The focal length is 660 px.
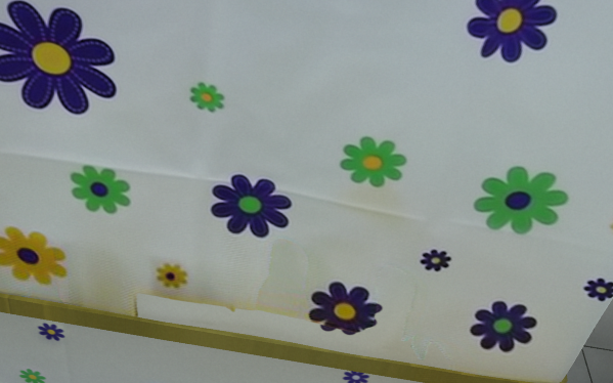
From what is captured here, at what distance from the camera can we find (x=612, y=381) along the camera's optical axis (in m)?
1.586

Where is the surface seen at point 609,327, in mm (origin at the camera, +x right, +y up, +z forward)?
(827, -370, 1788)

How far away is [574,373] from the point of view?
1649 millimetres

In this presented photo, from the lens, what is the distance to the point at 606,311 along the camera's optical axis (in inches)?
72.06

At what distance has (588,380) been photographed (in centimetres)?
163.9

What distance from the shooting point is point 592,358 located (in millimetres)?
1693

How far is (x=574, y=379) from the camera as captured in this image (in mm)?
1634

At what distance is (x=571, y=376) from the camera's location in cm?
164.0

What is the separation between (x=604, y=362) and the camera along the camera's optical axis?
1.691 m

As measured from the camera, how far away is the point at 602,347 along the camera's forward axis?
172.7cm

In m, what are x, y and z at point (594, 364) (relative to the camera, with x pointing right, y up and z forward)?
(0.736, -0.441, 1.681)
